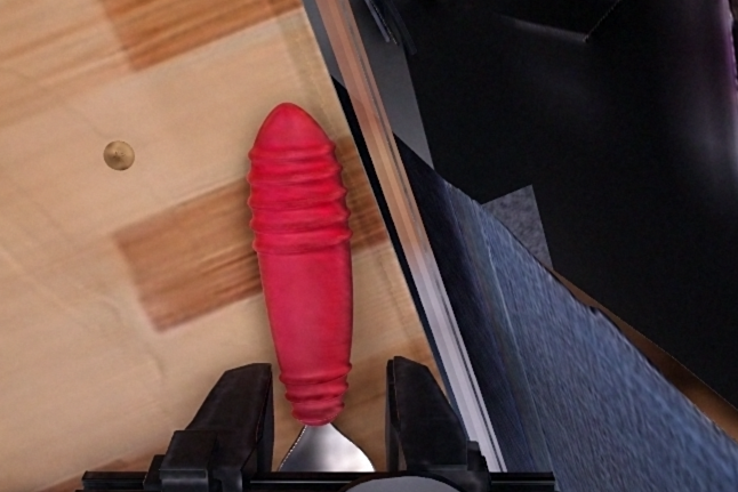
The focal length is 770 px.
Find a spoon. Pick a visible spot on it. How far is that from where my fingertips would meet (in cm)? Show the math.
Where the fingertips would meet: at (330, 392), depth: about 19.9 cm
Spoon: at (305, 234), depth: about 17.7 cm
Ahead = object depth - fingertip depth = 17.7 - 19.9 = -2.2 cm
Right of the fingertips: about -0.5 cm
Down from the fingertips: about -4.0 cm
Total distance = sqrt(ahead^2 + right^2 + down^2) = sqrt((-2.2)^2 + (-0.5)^2 + (-4.0)^2) = 4.6 cm
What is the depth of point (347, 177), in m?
0.191
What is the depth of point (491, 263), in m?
0.200
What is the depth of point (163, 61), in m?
0.172
